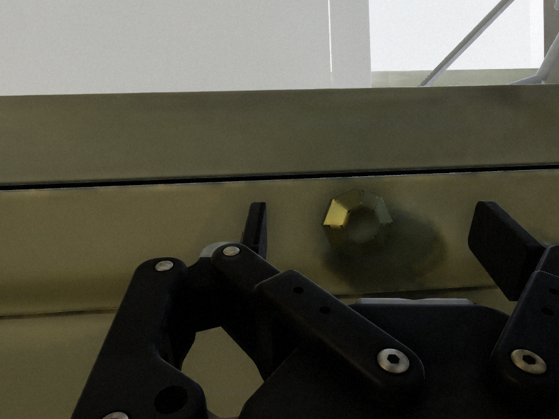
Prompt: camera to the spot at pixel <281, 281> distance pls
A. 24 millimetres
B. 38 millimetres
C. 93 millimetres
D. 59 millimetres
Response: C. 93 millimetres

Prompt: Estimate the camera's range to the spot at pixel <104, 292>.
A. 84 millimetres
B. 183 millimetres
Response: B. 183 millimetres

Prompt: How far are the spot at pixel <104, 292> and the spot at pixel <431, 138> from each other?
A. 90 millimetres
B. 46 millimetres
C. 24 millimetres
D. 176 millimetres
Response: D. 176 millimetres

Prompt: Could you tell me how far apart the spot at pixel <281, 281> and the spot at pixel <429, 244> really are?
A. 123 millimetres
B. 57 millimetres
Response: A. 123 millimetres

